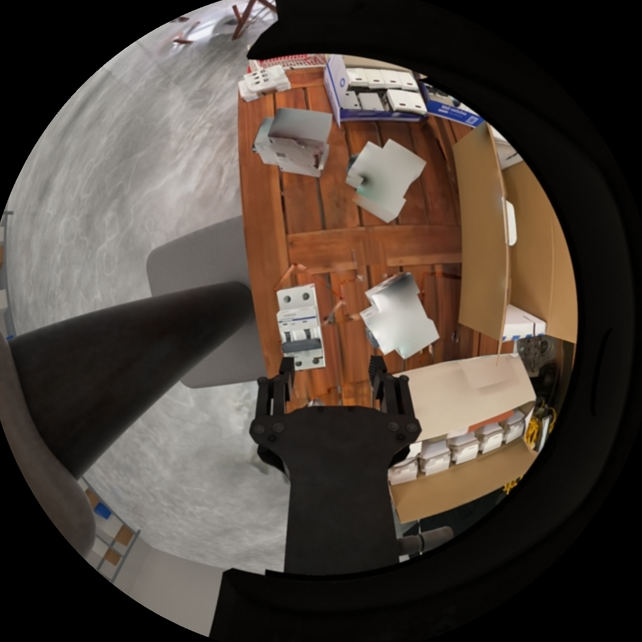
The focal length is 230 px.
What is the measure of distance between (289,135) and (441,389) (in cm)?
33.8

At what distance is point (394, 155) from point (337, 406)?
27.5 centimetres

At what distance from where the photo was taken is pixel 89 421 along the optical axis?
97 mm

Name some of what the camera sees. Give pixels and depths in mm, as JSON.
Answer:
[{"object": "circuit breaker", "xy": [305, 314], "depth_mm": 223}, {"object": "small open cardboard box", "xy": [335, 84], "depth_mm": 179}]

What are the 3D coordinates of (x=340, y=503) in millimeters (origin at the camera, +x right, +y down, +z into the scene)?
(8, 74, 73)

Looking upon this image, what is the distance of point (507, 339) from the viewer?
0.684 feet

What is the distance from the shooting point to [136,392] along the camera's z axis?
159 mm

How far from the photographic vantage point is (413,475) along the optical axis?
0.260 meters

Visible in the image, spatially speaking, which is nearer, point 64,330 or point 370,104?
point 64,330

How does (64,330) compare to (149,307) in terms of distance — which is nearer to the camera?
(64,330)

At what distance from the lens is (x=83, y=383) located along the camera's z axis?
0.330 feet

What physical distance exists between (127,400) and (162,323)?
10.4 centimetres

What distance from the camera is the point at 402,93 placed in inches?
7.44

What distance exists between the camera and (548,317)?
0.201 metres

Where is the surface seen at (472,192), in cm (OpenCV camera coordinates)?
(20.2, -17.1, 22.8)

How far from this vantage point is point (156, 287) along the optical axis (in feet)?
1.919

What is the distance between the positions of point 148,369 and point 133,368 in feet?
0.072

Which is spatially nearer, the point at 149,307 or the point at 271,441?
the point at 271,441
